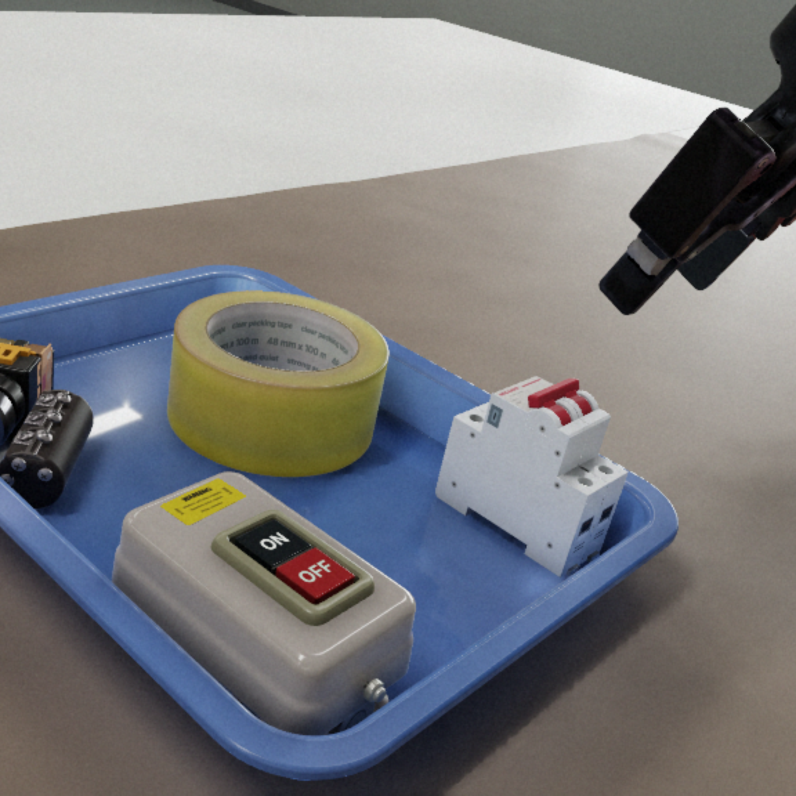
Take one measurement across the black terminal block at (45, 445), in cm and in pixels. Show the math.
Physical span: about 2.9 cm
Edges: (19, 430), (75, 463)
Apparent span = sqrt((75 - 19)^2 + (463 - 430)^2) = 65 px
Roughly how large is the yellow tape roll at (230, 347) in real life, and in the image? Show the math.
Physical span: about 10.6 cm
Edges: (170, 366), (379, 401)
Apparent span = sqrt((379 - 170)^2 + (401 - 366)^2) = 212 px
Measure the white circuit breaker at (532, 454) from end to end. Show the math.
Physical span: about 8.2 cm
Edges: (466, 411), (614, 508)
Apparent span = sqrt((614 - 466)^2 + (508 - 411)^2) = 177 px
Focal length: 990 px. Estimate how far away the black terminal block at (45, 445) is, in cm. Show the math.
Depth = focal length * physical span / apparent span = 990 * 2.9 / 65 = 44.2 cm
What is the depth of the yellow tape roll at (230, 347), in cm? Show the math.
Depth = focal length * physical span / apparent span = 990 * 10.6 / 212 = 49.5 cm
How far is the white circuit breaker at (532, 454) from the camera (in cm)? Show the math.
Depth = focal length * physical span / apparent span = 990 * 8.2 / 177 = 45.9 cm
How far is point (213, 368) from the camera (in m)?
0.467
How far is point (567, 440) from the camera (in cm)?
43.1
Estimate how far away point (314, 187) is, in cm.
93.5
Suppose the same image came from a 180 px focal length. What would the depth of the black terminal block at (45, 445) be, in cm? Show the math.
Depth = focal length * physical span / apparent span = 180 * 2.9 / 65 = 8.0 cm
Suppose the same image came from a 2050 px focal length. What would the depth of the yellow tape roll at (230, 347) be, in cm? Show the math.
Depth = focal length * physical span / apparent span = 2050 * 10.6 / 212 = 102.5 cm
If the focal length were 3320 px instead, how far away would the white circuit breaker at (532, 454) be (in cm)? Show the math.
Depth = focal length * physical span / apparent span = 3320 * 8.2 / 177 = 153.8 cm
